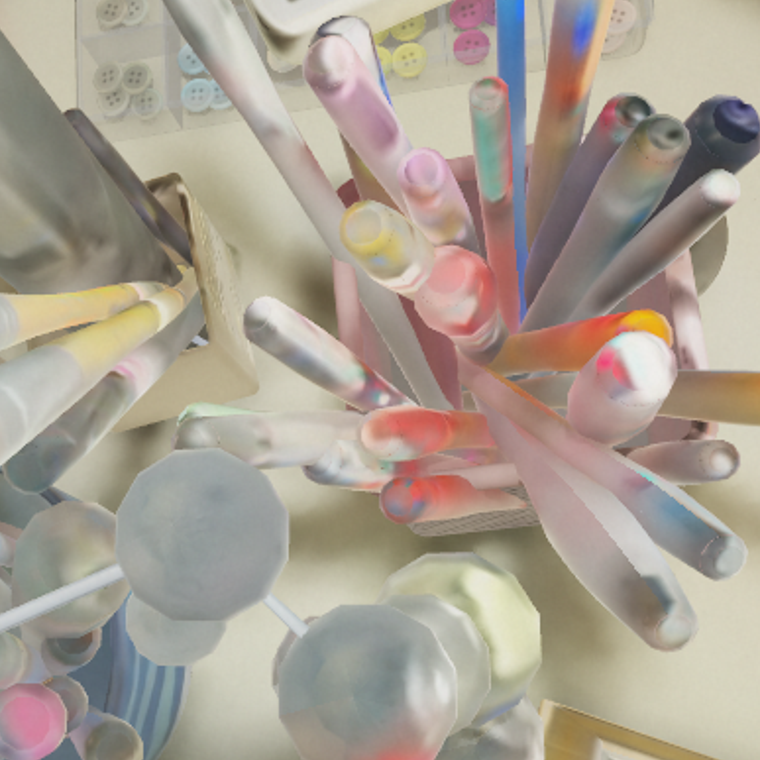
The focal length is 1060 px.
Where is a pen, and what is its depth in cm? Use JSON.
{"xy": [607, 546], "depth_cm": 17.5}
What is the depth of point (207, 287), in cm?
30.8
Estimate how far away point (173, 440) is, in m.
0.176
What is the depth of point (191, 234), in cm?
30.8
